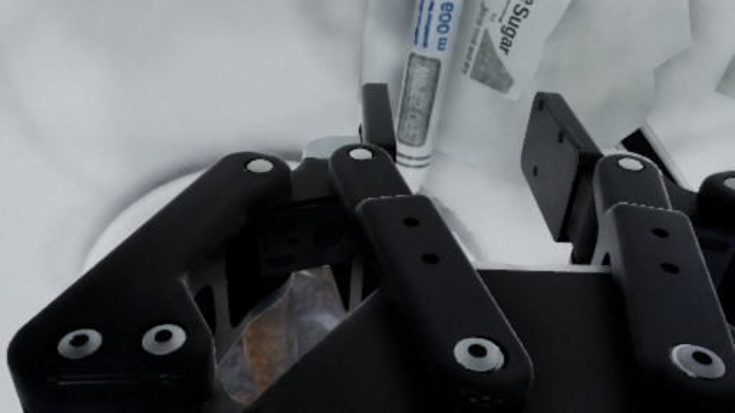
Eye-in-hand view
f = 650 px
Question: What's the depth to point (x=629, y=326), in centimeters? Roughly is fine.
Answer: From the lens, point (x=629, y=326) is about 8 cm away.

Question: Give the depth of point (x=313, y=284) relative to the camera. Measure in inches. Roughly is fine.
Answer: Point (x=313, y=284) lies at roughly 10 in from the camera.

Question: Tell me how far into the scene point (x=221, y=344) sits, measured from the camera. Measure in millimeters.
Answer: The z-distance from the camera to point (x=221, y=344) is 109 mm.

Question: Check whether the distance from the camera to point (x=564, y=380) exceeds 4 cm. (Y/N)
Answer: Y

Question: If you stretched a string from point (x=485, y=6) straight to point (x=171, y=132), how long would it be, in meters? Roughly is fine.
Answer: From point (x=485, y=6) to point (x=171, y=132) it is 0.13 m.

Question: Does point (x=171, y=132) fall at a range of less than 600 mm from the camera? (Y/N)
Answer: Y

